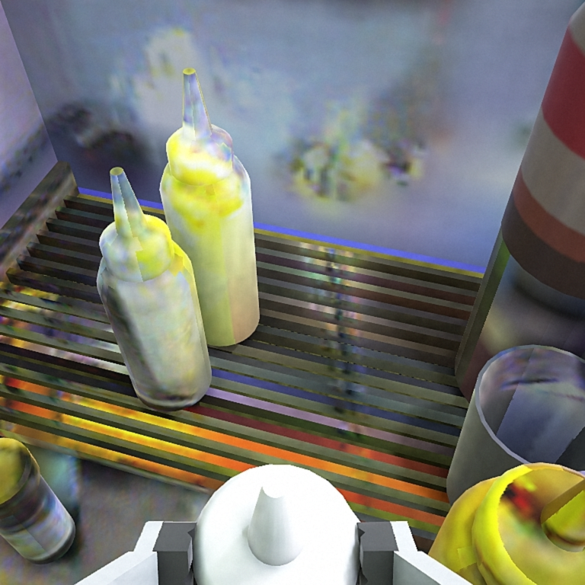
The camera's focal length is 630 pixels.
How far does the arm still need to advance before the fingertips are even with the yellow squeeze bottle located at column 219, row 222? Reply in plain English. Answer: Around 18.2 centimeters to go.
how far sideways is the yellow squeeze bottle located at column 219, row 222 from the tool tip
Reply in plain English. Answer: 3.6 centimeters left, roughly.
